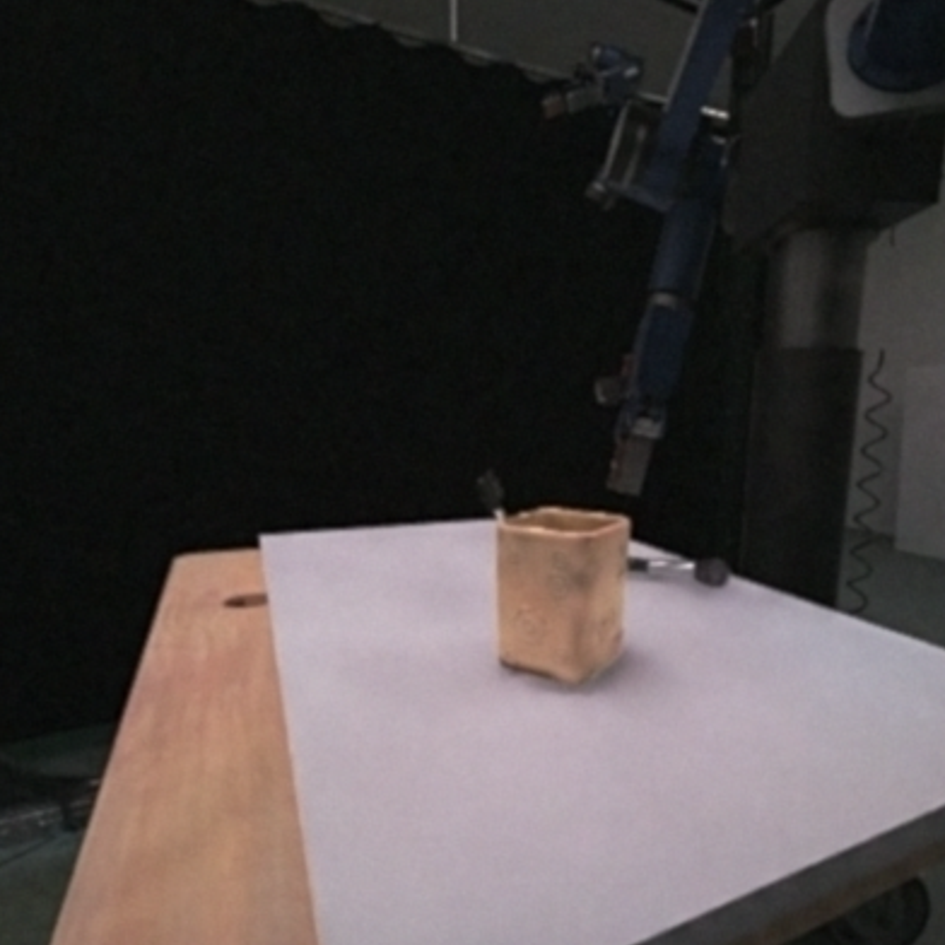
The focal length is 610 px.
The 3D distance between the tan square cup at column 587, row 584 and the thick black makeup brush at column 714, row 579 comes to 31.1 cm.
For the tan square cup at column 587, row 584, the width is 9.3 cm.
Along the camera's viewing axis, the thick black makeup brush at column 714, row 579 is 67.2 cm out.
